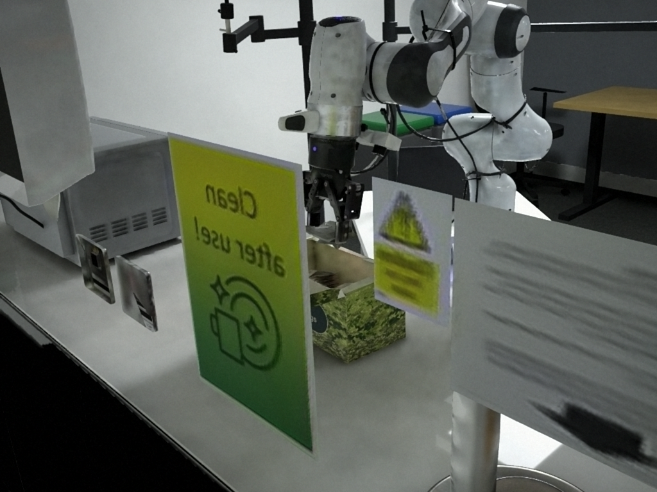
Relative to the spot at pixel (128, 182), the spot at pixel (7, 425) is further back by 0.23 meters.
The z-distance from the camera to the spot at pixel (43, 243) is 1.54 meters.
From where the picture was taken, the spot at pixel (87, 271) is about 1.01 meters away.
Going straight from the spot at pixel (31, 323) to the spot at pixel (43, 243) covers 0.31 meters.
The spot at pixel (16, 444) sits 1.72 meters from the camera.
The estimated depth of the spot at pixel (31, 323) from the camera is 1.28 meters.
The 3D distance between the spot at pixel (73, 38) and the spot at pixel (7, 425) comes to 1.10 meters.
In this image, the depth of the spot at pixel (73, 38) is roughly 1.09 meters.
